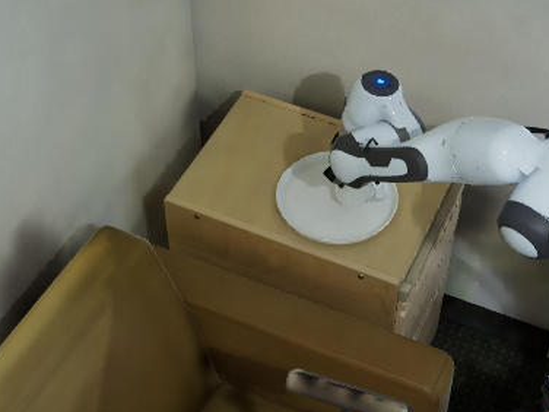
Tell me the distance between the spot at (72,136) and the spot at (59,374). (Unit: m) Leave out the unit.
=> 0.57
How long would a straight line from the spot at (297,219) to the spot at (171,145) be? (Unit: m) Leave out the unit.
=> 0.60
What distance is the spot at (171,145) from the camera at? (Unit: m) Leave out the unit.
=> 2.76
